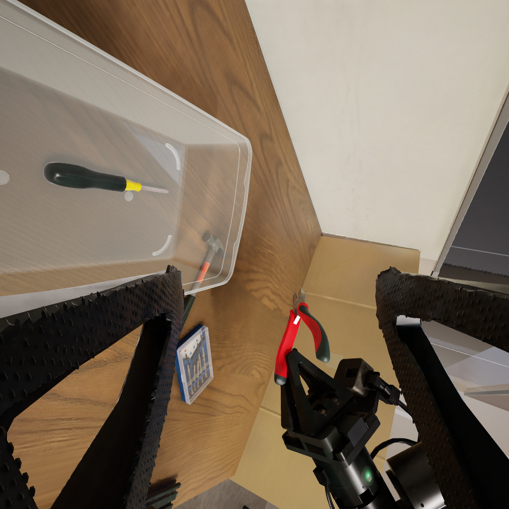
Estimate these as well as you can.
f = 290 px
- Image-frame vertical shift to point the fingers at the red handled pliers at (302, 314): down
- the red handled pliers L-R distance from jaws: right by 4.5 centimeters
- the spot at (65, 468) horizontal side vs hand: left
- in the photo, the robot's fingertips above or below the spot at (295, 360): above
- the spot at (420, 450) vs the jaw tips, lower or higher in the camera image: lower
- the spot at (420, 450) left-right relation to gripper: right
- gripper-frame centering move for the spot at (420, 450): right by 17.0 centimeters / down by 27.5 centimeters
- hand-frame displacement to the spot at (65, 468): left by 23.3 centimeters / down by 33.2 centimeters / forward by 13.6 centimeters
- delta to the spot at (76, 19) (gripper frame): left by 16.6 centimeters / up by 12.8 centimeters / forward by 24.7 centimeters
